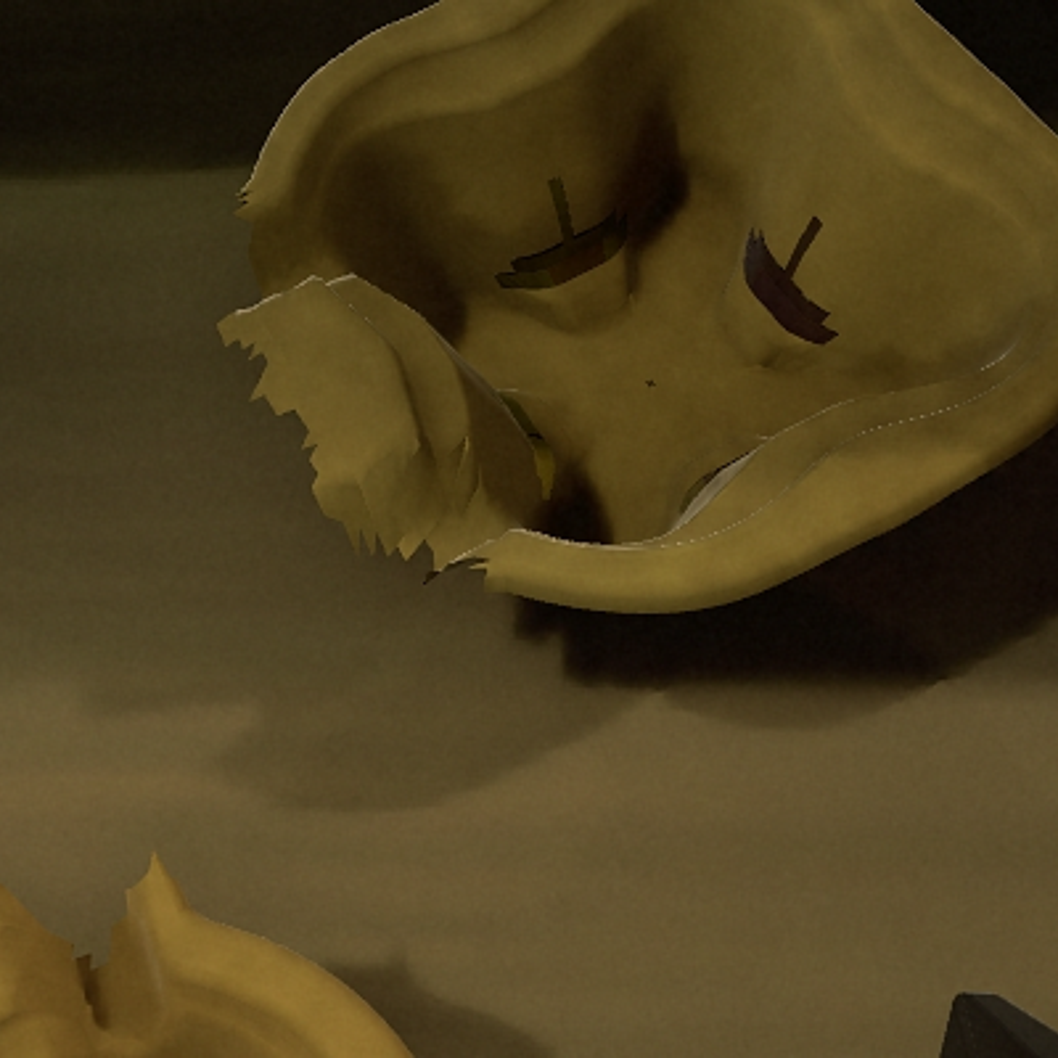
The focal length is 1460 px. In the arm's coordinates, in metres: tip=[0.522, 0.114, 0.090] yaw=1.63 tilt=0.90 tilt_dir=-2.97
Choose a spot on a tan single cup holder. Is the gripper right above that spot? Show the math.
Tan single cup holder: pixel (416, 345)
Going straight down, the gripper lands: below the picture
Error right in the picture ≈ -0.002 m
Error up in the picture ≈ 0.100 m
Picture right, in the arm's axes = (cos(yaw), sin(yaw)) = (cos(1.63), sin(1.63)) = (-0.059, 0.998)
Picture up, in the arm's axes = (-sin(yaw), cos(yaw)) = (-0.998, -0.059)
Move = error right · picture right + error up · picture up = -0.002 · (-0.059, 0.998) + 0.100 · (-0.998, -0.059) = (-0.100, -0.008) m
Goal = tip + move = (0.522, 0.114) + (-0.100, -0.008) = (0.422, 0.106) m
Distance to move = √((-0.100)² + (-0.008)²) = 0.100 m
Lined up (within 0.02 m)? 0.100 ≥ 0.02, so no
